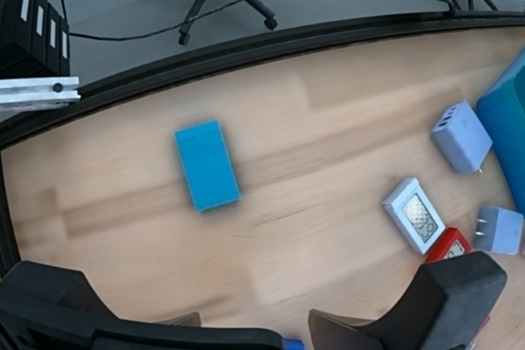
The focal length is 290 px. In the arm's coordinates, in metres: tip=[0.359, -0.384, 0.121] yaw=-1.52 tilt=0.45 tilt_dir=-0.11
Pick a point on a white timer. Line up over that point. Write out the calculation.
White timer: at (404, 210)
Spot straight below the gripper: (247, 281)
Error right in the image ≈ 0.133 m
Error up in the image ≈ 0.049 m
Image right, in the arm's axes = (cos(yaw), sin(yaw)) = (cos(-1.52), sin(-1.52)) = (0.051, -0.999)
Image up, in the arm's axes = (-sin(yaw), cos(yaw)) = (0.999, 0.051)
Move = error right × image right + error up × image up = 0.133 × (0.051, -0.999) + 0.049 × (0.999, 0.051) = (0.056, -0.130) m
New position = tip + move = (0.359, -0.384) + (0.056, -0.130) = (0.415, -0.514) m
Length of the move = √(0.056² + (-0.130)²) = 0.142 m
Lined up before the move (within 0.02 m)? 0.142 ≥ 0.02, so no
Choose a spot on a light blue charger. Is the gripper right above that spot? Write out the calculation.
Light blue charger: at (471, 151)
Spot straight below the gripper: (247, 281)
Error right in the image ≈ 0.206 m
Error up in the image ≈ 0.096 m
Image right, in the arm's axes = (cos(yaw), sin(yaw)) = (cos(-1.52), sin(-1.52)) = (0.051, -0.999)
Image up, in the arm's axes = (-sin(yaw), cos(yaw)) = (0.999, 0.051)
Move = error right × image right + error up × image up = 0.206 × (0.051, -0.999) + 0.096 × (0.999, 0.051) = (0.106, -0.201) m
New position = tip + move = (0.359, -0.384) + (0.106, -0.201) = (0.465, -0.585) m
Length of the move = √(0.106² + (-0.201)²) = 0.227 m
Lined up (within 0.02 m)? 0.227 ≥ 0.02, so no
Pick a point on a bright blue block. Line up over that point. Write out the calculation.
Bright blue block: at (208, 172)
Spot straight below the gripper: (247, 281)
Error right in the image ≈ -0.026 m
Error up in the image ≈ 0.086 m
Image right, in the arm's axes = (cos(yaw), sin(yaw)) = (cos(-1.52), sin(-1.52)) = (0.051, -0.999)
Image up, in the arm's axes = (-sin(yaw), cos(yaw)) = (0.999, 0.051)
Move = error right × image right + error up × image up = -0.026 × (0.051, -0.999) + 0.086 × (0.999, 0.051) = (0.085, 0.030) m
New position = tip + move = (0.359, -0.384) + (0.085, 0.030) = (0.444, -0.354) m
Length of the move = √(0.085² + 0.030²) = 0.090 m
Lined up before the move (within 0.02 m)? 0.090 ≥ 0.02, so no
